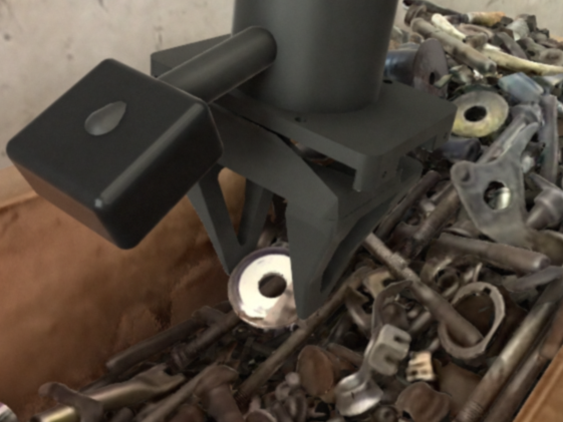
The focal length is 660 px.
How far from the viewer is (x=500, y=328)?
0.939ft

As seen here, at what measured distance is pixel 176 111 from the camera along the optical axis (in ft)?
0.570

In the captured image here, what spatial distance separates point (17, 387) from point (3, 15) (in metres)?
0.228

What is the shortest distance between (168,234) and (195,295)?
0.055 meters

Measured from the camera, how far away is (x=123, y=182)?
0.164 metres

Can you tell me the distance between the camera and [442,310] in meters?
0.308

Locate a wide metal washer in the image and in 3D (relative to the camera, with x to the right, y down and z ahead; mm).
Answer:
(483, 127), at (115, -47, 372)

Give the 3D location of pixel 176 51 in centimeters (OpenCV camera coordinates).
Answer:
(-4.0, -6.1, 25.5)

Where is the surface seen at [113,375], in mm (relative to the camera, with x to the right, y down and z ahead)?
(-84, 82, 335)

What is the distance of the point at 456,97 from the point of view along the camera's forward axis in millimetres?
405

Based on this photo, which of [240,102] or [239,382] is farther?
[239,382]

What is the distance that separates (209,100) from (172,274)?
17.5 cm

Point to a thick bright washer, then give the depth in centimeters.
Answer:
[244,286], 29.9 centimeters

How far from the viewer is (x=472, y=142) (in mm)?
357

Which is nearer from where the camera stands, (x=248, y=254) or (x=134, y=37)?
(x=248, y=254)

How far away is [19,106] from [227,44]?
10.95 inches

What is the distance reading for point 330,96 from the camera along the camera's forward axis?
22.1 centimetres

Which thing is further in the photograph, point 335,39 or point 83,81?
point 335,39

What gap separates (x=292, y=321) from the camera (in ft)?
0.944

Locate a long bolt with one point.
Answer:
(498, 375)
